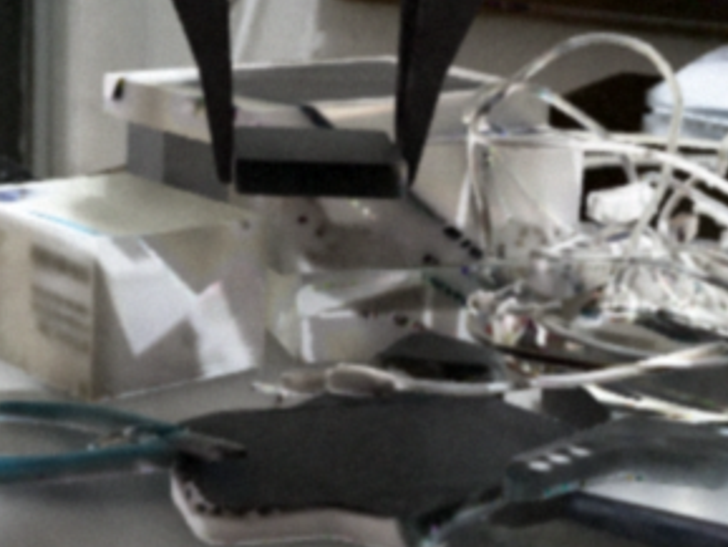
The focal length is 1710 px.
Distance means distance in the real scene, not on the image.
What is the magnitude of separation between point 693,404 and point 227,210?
0.597ft

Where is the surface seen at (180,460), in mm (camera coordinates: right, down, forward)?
(-53, 54, 498)

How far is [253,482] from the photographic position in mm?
487

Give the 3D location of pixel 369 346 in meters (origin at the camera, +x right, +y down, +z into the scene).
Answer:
(0.002, 0.027, 0.637)

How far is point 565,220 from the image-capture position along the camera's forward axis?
656 mm

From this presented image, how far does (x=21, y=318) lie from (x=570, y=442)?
214 mm

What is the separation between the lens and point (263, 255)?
2.009 feet

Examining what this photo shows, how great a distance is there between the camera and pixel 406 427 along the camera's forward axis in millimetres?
538

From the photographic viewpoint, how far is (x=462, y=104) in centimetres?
63.3

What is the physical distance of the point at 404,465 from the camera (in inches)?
19.94

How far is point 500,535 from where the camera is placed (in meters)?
0.46

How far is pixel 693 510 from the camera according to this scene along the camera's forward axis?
463 mm

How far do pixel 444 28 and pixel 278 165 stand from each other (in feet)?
0.17

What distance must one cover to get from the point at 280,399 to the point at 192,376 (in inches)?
1.68

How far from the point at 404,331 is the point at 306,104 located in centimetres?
10.2

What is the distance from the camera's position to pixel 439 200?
2.071 ft

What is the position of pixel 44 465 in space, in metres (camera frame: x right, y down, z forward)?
(-0.092, 0.055, 0.499)
